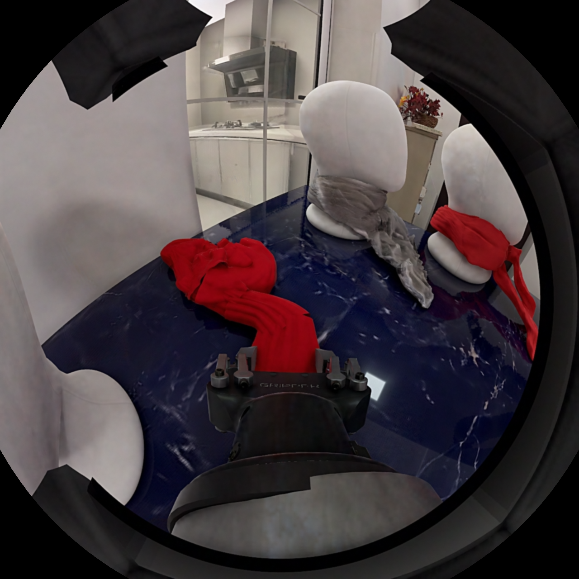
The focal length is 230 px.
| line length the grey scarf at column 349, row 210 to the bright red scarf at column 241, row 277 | 0.214 m |
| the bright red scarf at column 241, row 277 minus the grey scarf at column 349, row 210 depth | -0.085 m |
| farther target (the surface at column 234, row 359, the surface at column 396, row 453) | The surface at column 234, row 359 |
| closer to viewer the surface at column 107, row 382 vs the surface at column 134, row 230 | The surface at column 107, row 382 |
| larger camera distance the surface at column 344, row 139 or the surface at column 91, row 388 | The surface at column 344, row 139 |
